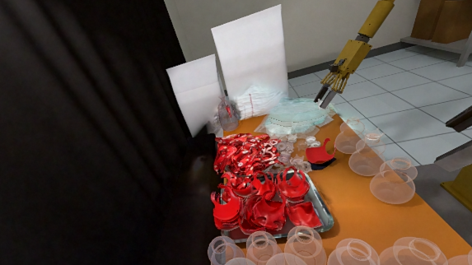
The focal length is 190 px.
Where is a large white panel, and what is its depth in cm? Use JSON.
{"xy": [251, 62], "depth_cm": 103.3}
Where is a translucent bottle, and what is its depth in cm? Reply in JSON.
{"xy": [230, 122], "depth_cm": 111.2}
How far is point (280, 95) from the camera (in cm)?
112.6
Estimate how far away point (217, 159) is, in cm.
80.0
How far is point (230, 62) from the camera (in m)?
1.05
